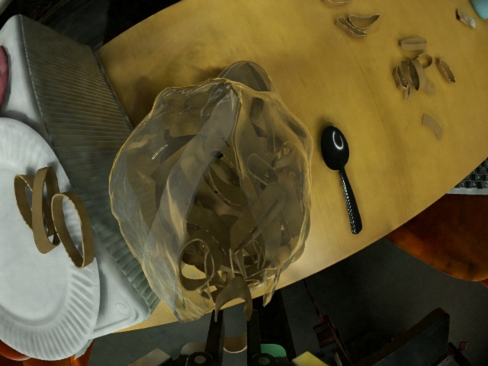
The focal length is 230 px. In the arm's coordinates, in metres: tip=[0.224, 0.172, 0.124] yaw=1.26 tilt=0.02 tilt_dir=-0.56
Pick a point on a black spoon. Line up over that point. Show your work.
Black spoon: at (330, 144)
Going straight down, the gripper lands at: (237, 280)
Offset right in the image: about 0.119 m
Offset up in the image: about 0.115 m
Image right, in the arm's axes = (cos(yaw), sin(yaw)) = (cos(1.26), sin(1.26)) = (0.306, 0.952)
Image up, in the arm's axes = (-sin(yaw), cos(yaw)) = (-0.952, 0.306)
Move = offset right * image right + offset up * image up = 0.119 * (0.306, 0.952) + 0.115 * (-0.952, 0.306) = (-0.073, 0.148) m
Goal = tip + move = (0.224, 0.172) + (-0.073, 0.148) = (0.151, 0.320) m
Length of the move = sqrt((-0.073)^2 + 0.148^2) = 0.165 m
Lined up already (within 0.02 m)? 0.165 >= 0.02, so no
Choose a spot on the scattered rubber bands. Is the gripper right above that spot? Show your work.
Scattered rubber bands: at (418, 68)
Going straight down, the gripper lands at: (237, 280)
Offset right in the image: about 0.269 m
Offset up in the image: about 0.241 m
Image right, in the arm's axes = (cos(yaw), sin(yaw)) = (cos(1.26), sin(1.26)) = (0.306, 0.952)
Image up, in the arm's axes = (-sin(yaw), cos(yaw)) = (-0.952, 0.306)
Move = offset right * image right + offset up * image up = 0.269 * (0.306, 0.952) + 0.241 * (-0.952, 0.306) = (-0.147, 0.330) m
Goal = tip + move = (0.224, 0.172) + (-0.147, 0.330) = (0.077, 0.502) m
Length of the move = sqrt((-0.147)^2 + 0.330^2) = 0.361 m
Lined up (within 0.02 m)? 0.361 >= 0.02, so no
